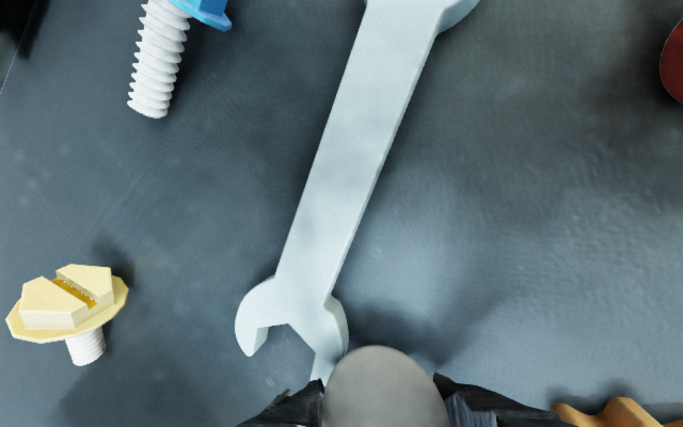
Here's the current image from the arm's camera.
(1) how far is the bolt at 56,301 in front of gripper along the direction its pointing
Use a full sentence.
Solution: The approach-axis offset between the TCP and the bolt at 56,301 is 15 mm.
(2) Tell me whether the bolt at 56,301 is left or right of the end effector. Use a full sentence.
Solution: The bolt at 56,301 lies to the gripper's left.
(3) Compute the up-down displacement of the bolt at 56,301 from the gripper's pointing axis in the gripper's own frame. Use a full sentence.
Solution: Seen from the wrist camera, the bolt at 56,301 sits off the gripper axis vertically, at 22 mm up.
